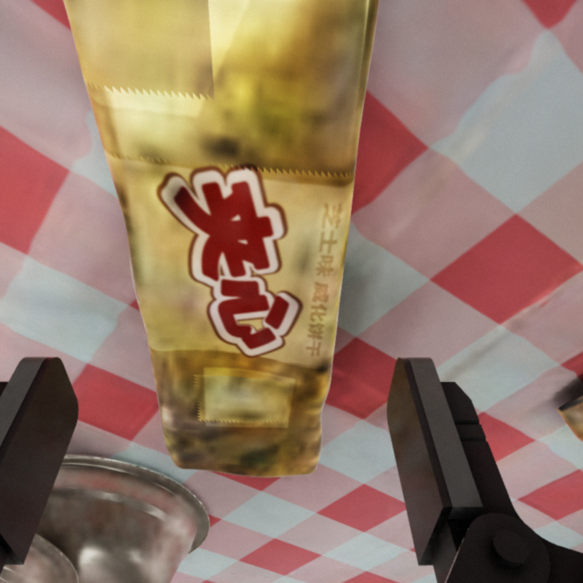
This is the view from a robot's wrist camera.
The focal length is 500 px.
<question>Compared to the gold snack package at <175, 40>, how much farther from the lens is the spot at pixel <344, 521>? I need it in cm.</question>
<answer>20.3 cm</answer>
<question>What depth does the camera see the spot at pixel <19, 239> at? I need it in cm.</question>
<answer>17.1 cm</answer>
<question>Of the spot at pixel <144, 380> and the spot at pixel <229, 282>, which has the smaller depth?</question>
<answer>the spot at pixel <229, 282></answer>
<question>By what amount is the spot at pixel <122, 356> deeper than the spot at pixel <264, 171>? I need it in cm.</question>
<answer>9.7 cm</answer>
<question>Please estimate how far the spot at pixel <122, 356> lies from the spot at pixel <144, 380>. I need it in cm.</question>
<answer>1.6 cm</answer>
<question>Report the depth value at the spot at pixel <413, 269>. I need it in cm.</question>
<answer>18.3 cm</answer>
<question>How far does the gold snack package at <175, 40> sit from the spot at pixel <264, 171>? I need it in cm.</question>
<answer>3.0 cm</answer>
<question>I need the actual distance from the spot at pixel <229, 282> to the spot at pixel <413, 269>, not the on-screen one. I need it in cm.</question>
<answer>8.0 cm</answer>
